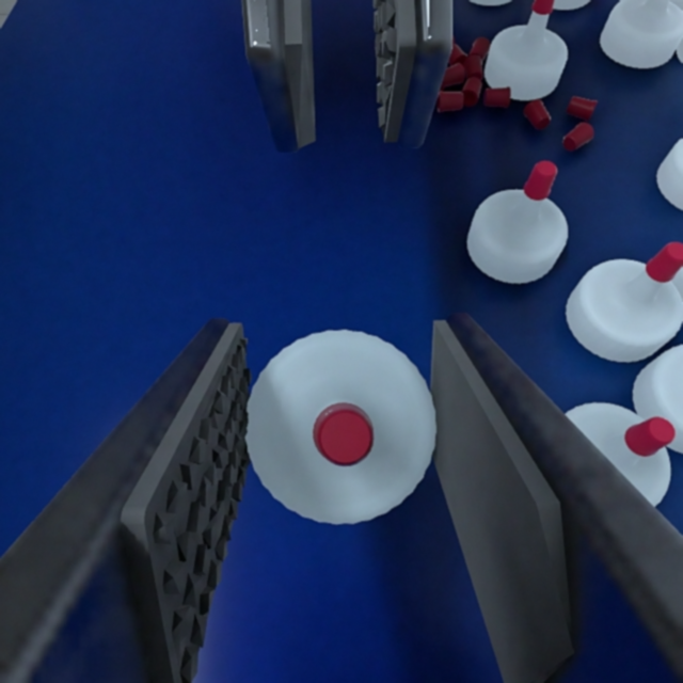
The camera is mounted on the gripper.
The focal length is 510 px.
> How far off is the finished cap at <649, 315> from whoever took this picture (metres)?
0.163 metres.
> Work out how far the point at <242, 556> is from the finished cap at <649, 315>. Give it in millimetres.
145 millimetres.
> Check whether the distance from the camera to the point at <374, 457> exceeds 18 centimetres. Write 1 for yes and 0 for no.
0
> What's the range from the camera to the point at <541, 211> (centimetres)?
18.2 centimetres.
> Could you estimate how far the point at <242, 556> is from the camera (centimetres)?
14.9 centimetres.
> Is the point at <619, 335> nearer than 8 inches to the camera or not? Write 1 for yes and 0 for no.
1
